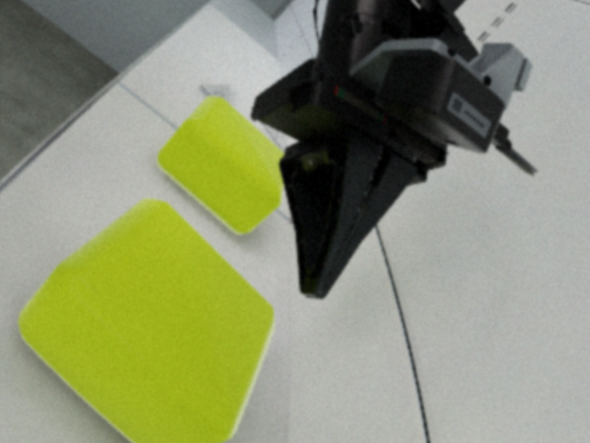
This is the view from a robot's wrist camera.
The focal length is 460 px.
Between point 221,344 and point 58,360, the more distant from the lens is point 221,344.
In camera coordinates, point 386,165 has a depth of 8.8 in.
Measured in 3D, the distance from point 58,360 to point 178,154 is 10.1 in.
